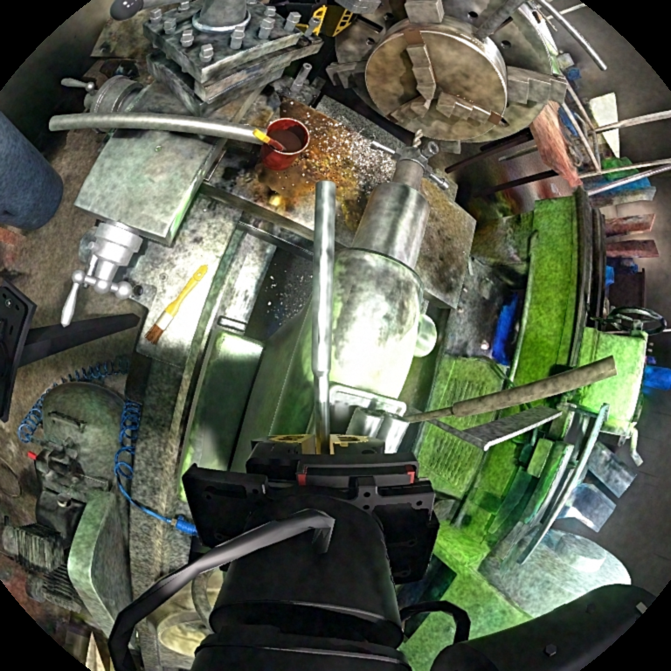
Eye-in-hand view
Input: Is the lathe tailstock at x=369, y=337 within 2 in of the gripper's line of approach?
(A) No
(B) Yes
Output: (A)
Input: The lathe tailstock at x=369, y=337: still ahead of the fingertips after they advance 3 in in the direction they face?
(A) No
(B) Yes
Output: (A)
Input: Along the direction of approach, how far does the slide crank at x=114, y=239 lie ahead of the tips?
(A) 2.3 in
(B) 4.5 in
Output: (A)
Input: Looking at the image, does the tool post at x=197, y=58 sit to the right of the end effector?
(A) Yes
(B) No
Output: (B)
Input: how far left or right do the fingers have to go to be in line with the slide crank at x=114, y=239
(A) left 9.1 in
(B) right 9.1 in
Output: (A)
